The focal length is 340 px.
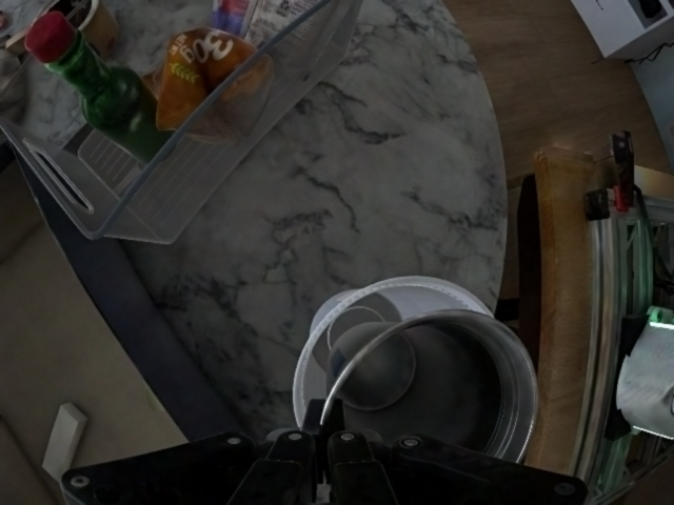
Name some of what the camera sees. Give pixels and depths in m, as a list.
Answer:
- rectangular block (63,447): 0.222 m
- clear storage container (214,147): 0.212 m

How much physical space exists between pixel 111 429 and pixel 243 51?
13.70 inches

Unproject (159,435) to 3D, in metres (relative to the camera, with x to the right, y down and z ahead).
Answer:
(-0.163, 0.168, 0.258)

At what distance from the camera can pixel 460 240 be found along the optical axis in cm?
31.1

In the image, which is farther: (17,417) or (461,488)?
(17,417)

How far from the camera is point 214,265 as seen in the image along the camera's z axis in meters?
0.278

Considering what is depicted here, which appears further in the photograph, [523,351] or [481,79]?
[481,79]

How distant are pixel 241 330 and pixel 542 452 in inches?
16.52

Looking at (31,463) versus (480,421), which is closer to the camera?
(480,421)

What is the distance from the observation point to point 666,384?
0.810 ft

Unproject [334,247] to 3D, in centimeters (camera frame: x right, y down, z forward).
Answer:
(-0.2, -0.4, 29.3)

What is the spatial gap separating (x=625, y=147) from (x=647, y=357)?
0.261 metres

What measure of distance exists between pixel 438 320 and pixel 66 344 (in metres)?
0.326

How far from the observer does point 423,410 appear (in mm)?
203

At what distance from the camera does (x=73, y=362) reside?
25.0 cm

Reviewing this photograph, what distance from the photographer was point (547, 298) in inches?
14.76

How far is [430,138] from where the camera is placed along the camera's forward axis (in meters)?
0.310

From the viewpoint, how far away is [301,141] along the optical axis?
0.293 meters
